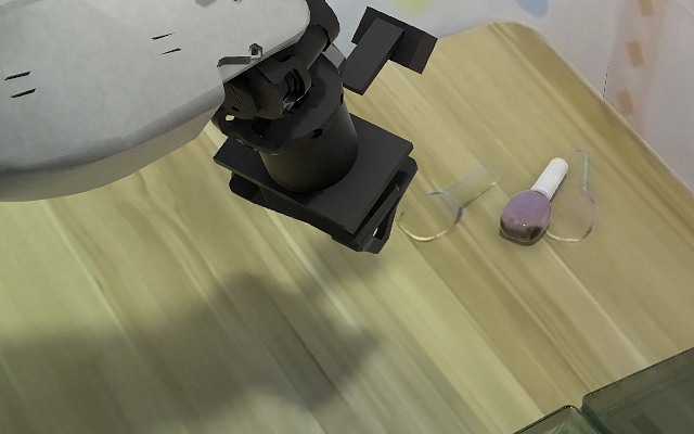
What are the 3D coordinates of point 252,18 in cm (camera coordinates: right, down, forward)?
(-4.8, -10.0, 88.7)

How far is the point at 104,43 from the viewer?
865 millimetres

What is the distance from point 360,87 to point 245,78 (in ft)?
0.452

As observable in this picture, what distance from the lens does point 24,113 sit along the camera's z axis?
85.0cm

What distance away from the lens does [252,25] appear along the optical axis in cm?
88.6

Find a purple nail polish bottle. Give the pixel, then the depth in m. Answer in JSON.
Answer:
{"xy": [526, 212], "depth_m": 1.279}

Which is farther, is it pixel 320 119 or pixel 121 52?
pixel 320 119

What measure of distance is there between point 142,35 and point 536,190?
0.498 m

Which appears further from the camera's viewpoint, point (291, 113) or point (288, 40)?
point (291, 113)

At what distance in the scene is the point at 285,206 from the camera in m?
1.050

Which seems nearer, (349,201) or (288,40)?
(288,40)

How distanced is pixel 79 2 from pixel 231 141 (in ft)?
0.675

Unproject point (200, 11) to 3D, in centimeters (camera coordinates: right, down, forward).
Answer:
(-7.4, -10.3, 88.1)

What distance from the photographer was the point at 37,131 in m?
0.851

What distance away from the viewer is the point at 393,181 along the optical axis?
1043mm

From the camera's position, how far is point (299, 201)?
3.358ft

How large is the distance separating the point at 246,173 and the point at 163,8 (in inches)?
7.25

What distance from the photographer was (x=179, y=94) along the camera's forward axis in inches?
34.24
